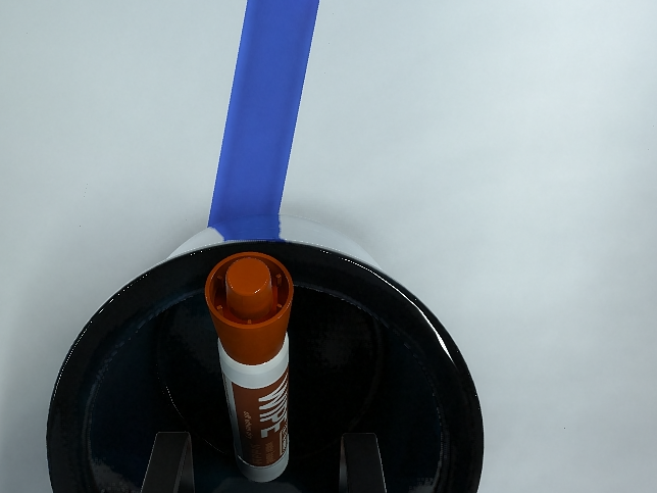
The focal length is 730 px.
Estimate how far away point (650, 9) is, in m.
0.24
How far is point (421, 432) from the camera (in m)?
0.20
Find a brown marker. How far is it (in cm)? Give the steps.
Position in the image: (264, 426)
Opposite edges: (228, 410), (287, 406)
Size in pixels = sqrt((287 - 228)^2 + (410 - 406)^2) = 59 px
True size: about 1.6 cm
Depth = focal length * true size / size in pixels = 730 * 1.6 / 59 = 19.8 cm
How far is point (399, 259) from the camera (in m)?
0.26
